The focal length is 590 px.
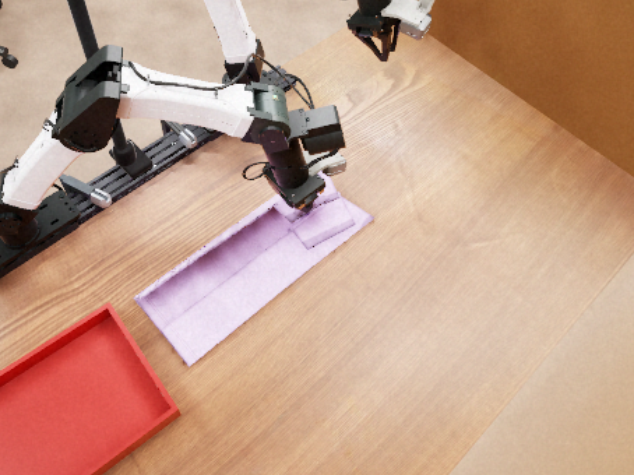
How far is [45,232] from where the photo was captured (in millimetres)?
1025

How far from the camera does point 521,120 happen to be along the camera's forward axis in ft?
4.276

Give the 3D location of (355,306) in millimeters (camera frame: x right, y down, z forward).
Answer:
(66, 119, 1059)

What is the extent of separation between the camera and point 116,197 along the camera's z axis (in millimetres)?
1110

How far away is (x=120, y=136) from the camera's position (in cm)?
105.7

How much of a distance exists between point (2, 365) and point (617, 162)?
48.82 inches

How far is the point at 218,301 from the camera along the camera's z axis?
103.0 centimetres

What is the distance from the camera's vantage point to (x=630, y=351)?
1.800 feet

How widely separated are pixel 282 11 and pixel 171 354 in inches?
75.14

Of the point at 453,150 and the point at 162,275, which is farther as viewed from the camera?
the point at 453,150

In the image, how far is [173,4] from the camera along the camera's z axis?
2450 millimetres

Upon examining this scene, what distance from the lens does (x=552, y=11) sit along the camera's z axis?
114.1cm

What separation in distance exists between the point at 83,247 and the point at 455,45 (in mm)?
951

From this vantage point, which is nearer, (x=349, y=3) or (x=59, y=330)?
(x=59, y=330)

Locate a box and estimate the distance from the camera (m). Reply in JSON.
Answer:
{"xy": [55, 443], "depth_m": 0.906}

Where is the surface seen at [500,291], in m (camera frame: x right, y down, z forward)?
(0.333, 0.094, 1.099)

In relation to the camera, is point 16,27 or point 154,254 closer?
point 154,254

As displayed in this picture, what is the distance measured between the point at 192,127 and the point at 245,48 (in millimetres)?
225
